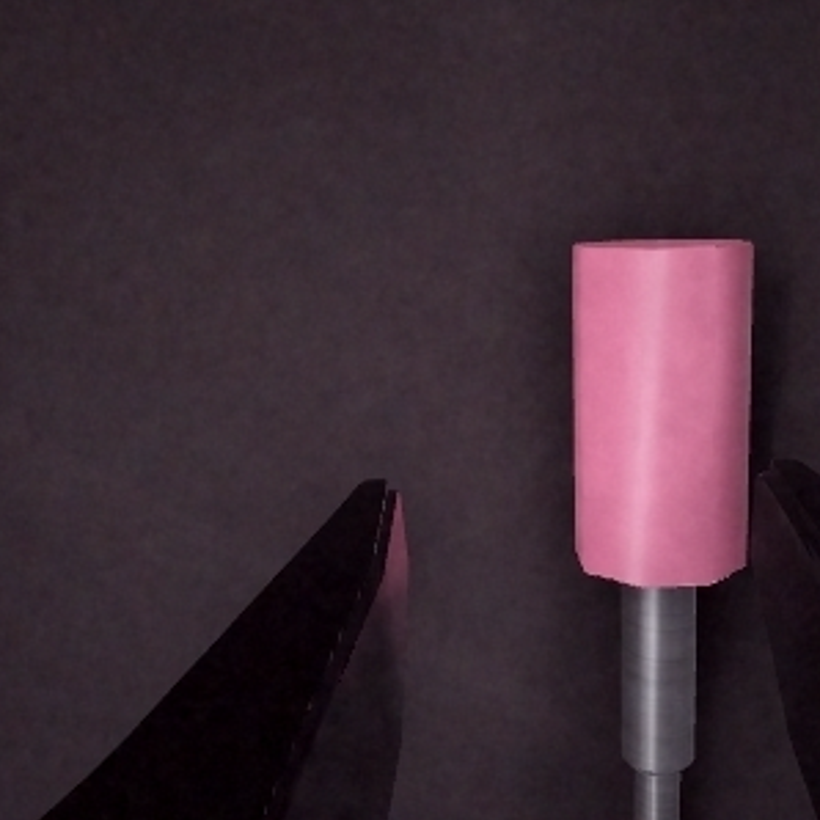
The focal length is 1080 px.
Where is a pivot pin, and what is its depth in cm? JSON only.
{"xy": [681, 350], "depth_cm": 10.3}
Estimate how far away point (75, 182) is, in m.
0.119
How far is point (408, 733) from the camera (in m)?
0.126
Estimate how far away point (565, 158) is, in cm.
12.1
